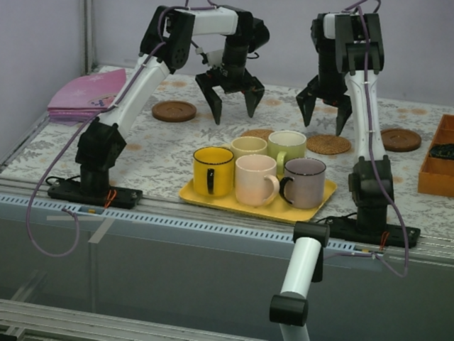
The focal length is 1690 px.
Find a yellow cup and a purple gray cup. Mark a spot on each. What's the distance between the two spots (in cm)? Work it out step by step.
Yellow cup: pixel (220, 177), depth ≈ 365.0 cm
Purple gray cup: pixel (296, 189), depth ≈ 360.4 cm
Difference across the image ≈ 16.6 cm
Depth difference = 365.0 - 360.4 = 4.6 cm
Total distance = sqrt(difference across the image^2 + depth difference^2) = sqrt(16.6^2 + 4.6^2) = 17.2 cm
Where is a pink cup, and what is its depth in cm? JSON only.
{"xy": [248, 170], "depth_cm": 359.6}
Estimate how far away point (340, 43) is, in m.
3.528
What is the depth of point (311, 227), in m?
2.861
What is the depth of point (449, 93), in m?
4.207
